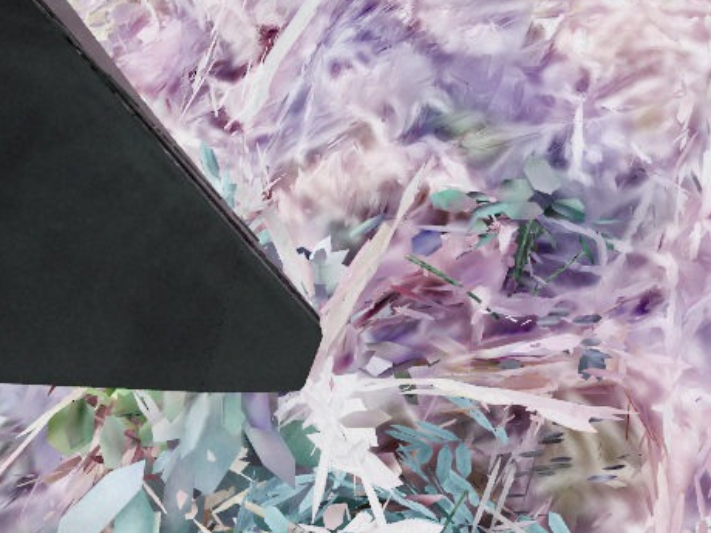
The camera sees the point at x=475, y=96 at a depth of 24.5 centimetres.
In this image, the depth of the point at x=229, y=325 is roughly 8.7 centimetres.
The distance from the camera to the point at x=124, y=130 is 6.9 centimetres.
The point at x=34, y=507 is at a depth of 25.0 centimetres.
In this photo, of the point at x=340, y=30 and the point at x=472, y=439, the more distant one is the point at x=340, y=30.
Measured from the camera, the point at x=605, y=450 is 18.6 centimetres away.
